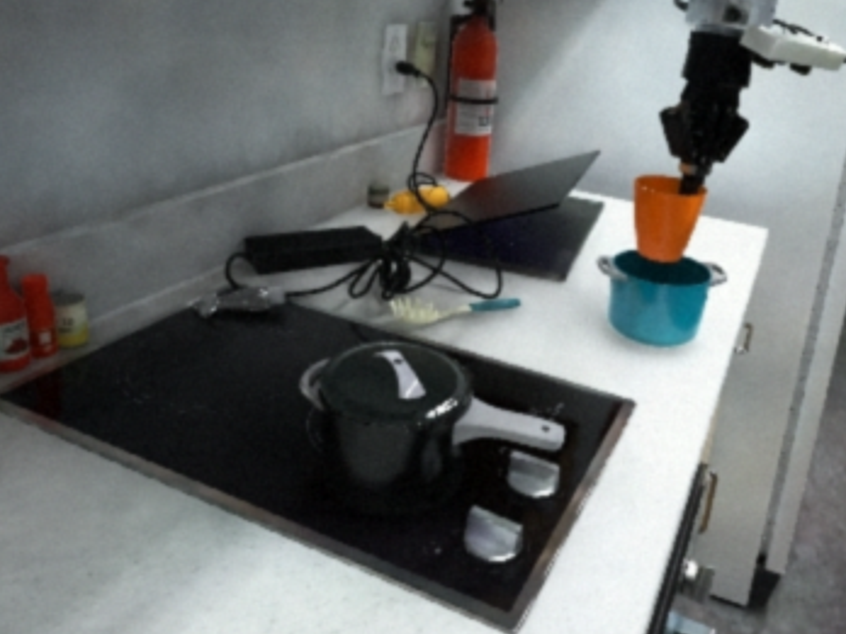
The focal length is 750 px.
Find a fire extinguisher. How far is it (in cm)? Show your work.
Position in the image: (463, 91)
Opposite edges: (447, 78), (495, 80)
Size in pixels = √((495 − 447)² + (80 − 78)²) = 48 px
True size ≈ 8.8 cm
Distance = focal length × true size ÷ size in pixels = 750 × 8.8 ÷ 48 = 137.5 cm
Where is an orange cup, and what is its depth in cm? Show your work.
Position in the image: (669, 219)
Opposite edges: (634, 218), (700, 218)
Size in pixels = 700 − 634 = 66 px
True size ≈ 6.8 cm
Distance = focal length × true size ÷ size in pixels = 750 × 6.8 ÷ 66 = 77.3 cm
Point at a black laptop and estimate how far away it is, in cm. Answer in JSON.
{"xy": [538, 202], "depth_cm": 100.0}
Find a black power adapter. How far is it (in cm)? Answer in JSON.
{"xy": [329, 251], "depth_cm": 96.2}
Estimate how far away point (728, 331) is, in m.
0.899
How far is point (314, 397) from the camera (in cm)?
54.9
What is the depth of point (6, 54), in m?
0.659
